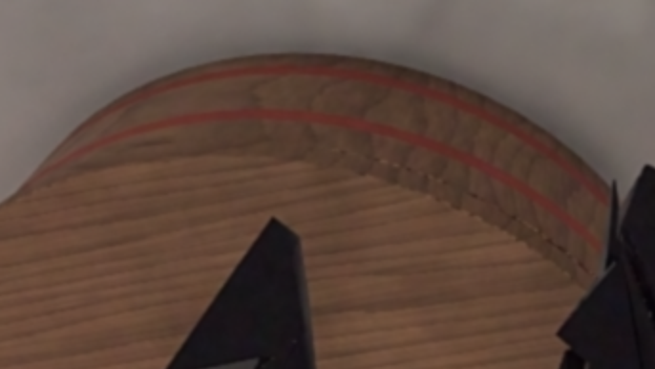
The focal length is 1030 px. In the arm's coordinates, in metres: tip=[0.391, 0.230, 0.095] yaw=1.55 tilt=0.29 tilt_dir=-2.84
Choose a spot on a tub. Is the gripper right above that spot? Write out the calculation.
Tub: at (507, 146)
Where the gripper would land: (485, 11)
Offset right in the image ≈ 0.005 m
Offset up in the image ≈ -0.022 m
Image right, in the arm's axes = (cos(yaw), sin(yaw)) = (cos(1.55), sin(1.55)) = (0.021, 1.000)
Image up, in the arm's axes = (-sin(yaw), cos(yaw)) = (-1.000, 0.021)
Move = offset right × image right + offset up × image up = 0.005 × (0.021, 1.000) + (-0.022) × (-1.000, 0.021) = (0.022, 0.005) m
Goal = tip + move = (0.391, 0.230) + (0.022, 0.005) = (0.413, 0.235) m
Length of the move = √(0.022² + 0.005²) = 0.023 m
Lined up (within 0.02 m)? 0.023 ≥ 0.02, so no
